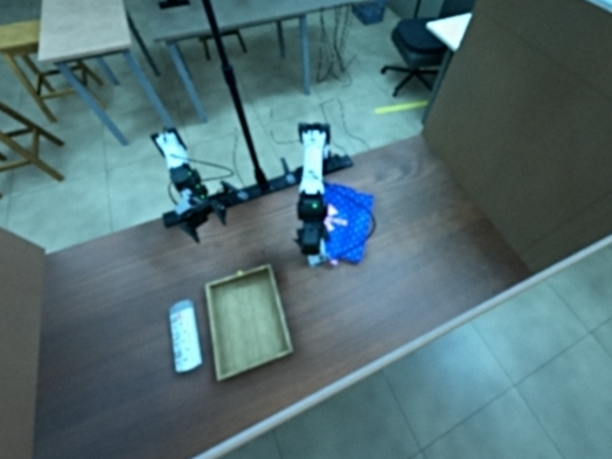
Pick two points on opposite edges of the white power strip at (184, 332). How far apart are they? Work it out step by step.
Actual span ≈ 20.5 cm
Endpoints: (180, 302), (189, 369)
Span in the image = √((189 - 180)² + (369 - 302)²) = 68 px
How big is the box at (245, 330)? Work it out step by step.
Actual span ≈ 29.8 cm
Endpoints: (232, 275), (255, 367)
Span in the image = √((255 - 232)² + (367 - 275)²) = 95 px
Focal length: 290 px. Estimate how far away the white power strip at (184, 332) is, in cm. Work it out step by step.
Depth = focal length · actual span / span in the image = 290 · 20.5 / 68 = 87.4 cm
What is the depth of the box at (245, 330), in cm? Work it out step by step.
Depth = focal length · actual span / span in the image = 290 · 29.8 / 95 = 91.0 cm
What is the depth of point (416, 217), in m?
1.181
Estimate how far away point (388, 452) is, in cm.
135.9
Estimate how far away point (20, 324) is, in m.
0.849
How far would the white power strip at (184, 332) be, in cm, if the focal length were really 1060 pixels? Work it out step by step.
Depth = focal length · actual span / span in the image = 1060 · 20.5 / 68 = 319.6 cm
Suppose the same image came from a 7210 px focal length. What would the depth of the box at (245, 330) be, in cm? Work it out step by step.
Depth = focal length · actual span / span in the image = 7210 · 29.8 / 95 = 2261.7 cm
